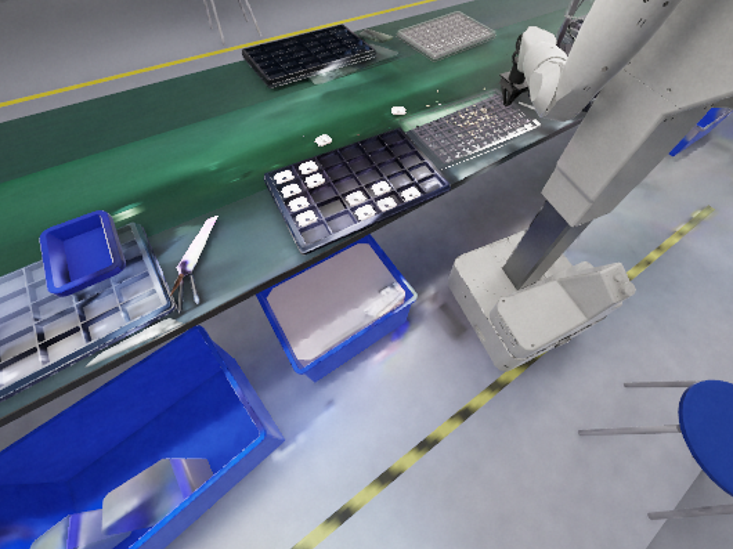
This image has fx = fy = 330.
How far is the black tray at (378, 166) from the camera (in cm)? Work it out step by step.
Physical span ≈ 47.1 cm
Opposite edges: (282, 214), (423, 152)
Span in the image = √((423 − 282)² + (214 − 152)²) = 154 px
Depth = focal length × physical span / span in the image = 330 × 47.1 / 154 = 100.9 cm
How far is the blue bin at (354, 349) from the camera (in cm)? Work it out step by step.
Physical span ≈ 51.9 cm
Opposite edges: (279, 341), (402, 276)
Span in the image = √((402 − 279)² + (341 − 276)²) = 139 px
Depth = focal length × physical span / span in the image = 330 × 51.9 / 139 = 123.2 cm
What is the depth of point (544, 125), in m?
1.206
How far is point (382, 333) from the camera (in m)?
1.440
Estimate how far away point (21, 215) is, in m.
0.868
